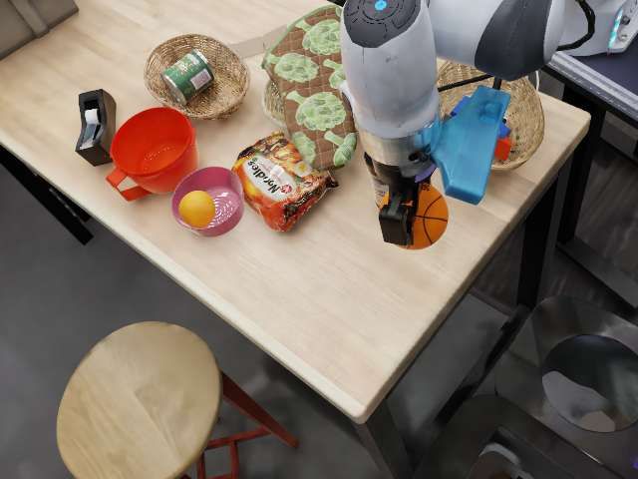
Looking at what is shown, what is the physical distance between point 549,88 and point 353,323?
1701mm

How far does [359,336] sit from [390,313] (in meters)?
0.055

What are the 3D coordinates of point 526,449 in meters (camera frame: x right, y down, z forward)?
(0.441, 0.445, 1.442)

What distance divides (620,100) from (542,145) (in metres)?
0.218

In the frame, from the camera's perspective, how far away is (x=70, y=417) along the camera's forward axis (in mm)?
1345

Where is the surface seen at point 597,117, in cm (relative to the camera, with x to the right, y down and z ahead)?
(61.2, -26.8, 149.4)

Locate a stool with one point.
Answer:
(113, 394)

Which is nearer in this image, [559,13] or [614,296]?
[559,13]

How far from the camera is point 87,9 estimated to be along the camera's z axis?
1440 mm

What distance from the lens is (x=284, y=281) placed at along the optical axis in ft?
3.342

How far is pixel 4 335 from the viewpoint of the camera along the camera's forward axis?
2296 mm

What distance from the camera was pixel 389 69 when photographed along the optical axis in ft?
1.946

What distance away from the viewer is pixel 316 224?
1058 millimetres

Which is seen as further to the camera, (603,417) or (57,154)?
(603,417)

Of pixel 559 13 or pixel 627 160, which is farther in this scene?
pixel 627 160

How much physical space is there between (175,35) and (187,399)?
0.712 metres

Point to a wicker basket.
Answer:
(244, 73)

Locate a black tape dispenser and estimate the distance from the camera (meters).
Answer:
(97, 127), 1.235 meters

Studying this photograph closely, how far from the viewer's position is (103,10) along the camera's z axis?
1.427 meters

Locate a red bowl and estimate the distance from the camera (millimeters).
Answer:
(165,162), 1177 millimeters

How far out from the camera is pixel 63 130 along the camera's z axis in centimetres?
127.3
